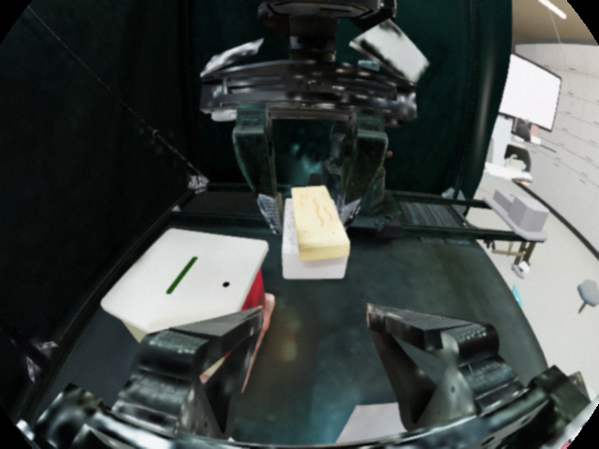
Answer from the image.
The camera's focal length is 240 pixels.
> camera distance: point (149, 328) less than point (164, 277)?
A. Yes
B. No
A. Yes
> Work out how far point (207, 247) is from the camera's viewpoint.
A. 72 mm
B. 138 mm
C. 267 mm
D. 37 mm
C. 267 mm
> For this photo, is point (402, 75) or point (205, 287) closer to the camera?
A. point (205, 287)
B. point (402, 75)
B. point (402, 75)
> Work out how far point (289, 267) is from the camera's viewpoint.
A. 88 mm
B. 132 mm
B. 132 mm
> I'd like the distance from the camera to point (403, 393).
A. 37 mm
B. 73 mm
B. 73 mm
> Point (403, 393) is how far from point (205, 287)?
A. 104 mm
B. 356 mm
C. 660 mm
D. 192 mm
D. 192 mm
